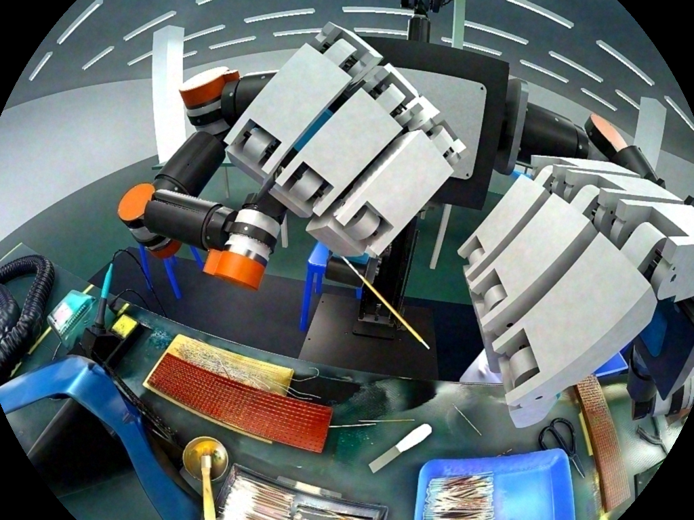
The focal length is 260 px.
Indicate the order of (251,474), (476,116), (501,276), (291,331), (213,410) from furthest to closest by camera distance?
(291,331), (476,116), (213,410), (251,474), (501,276)

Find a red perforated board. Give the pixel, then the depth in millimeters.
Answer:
(178,372), 355 millimeters

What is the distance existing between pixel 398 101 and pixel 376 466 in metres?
0.405

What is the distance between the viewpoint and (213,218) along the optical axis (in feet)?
1.086

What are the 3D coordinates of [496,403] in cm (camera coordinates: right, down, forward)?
(26.7, 25.7, 36.0)

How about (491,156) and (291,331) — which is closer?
(491,156)

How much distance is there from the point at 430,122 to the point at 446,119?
0.325 metres

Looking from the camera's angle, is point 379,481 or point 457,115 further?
point 457,115

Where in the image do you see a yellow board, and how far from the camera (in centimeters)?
(182, 343), 42.1 centimeters

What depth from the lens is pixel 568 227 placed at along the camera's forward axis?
0.215 ft

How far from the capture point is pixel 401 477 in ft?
0.875

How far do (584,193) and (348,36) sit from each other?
0.123m

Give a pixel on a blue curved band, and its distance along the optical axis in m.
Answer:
[177, 494], 0.164 m

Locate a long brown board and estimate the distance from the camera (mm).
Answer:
(588, 399), 312 mm

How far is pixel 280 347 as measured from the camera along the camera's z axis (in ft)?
4.359

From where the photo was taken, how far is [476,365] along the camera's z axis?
1.060m

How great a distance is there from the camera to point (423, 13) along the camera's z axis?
0.307 m

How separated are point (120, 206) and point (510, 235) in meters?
0.543

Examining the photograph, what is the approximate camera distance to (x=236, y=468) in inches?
9.76

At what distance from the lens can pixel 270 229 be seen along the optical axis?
1.151 ft

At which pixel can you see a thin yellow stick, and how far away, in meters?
[404,323], 0.123 meters

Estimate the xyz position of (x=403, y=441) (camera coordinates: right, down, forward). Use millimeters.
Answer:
(84, 268, 311)
